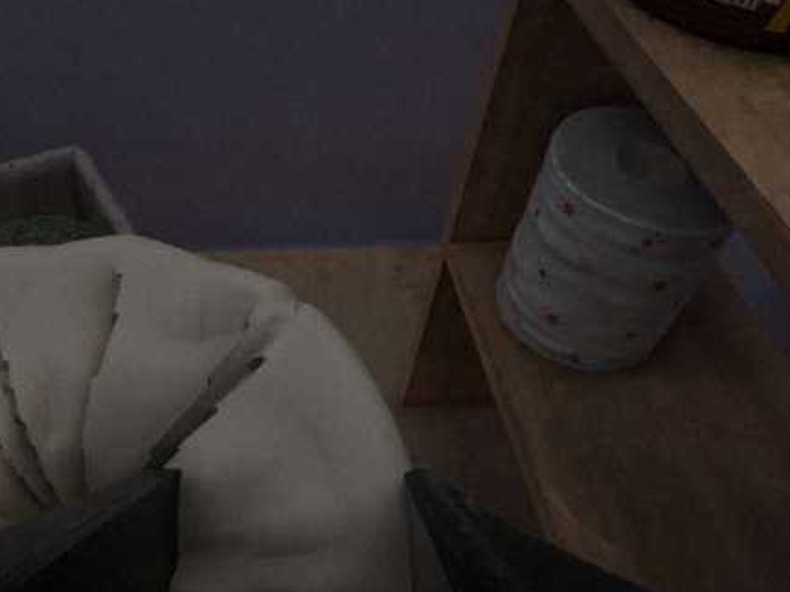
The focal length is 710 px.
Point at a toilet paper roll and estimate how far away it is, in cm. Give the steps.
Position in the image: (610, 291)
Endpoints: (531, 195), (694, 291)
Span in the image = sqrt((694 - 531)^2 + (291 - 195)^2) = 189 px
True span: about 10.2 cm
Depth = focal length * true span / span in the image = 710 * 10.2 / 189 = 38.3 cm
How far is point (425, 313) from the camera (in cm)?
57.0
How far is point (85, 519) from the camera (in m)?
0.076
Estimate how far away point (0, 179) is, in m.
0.561
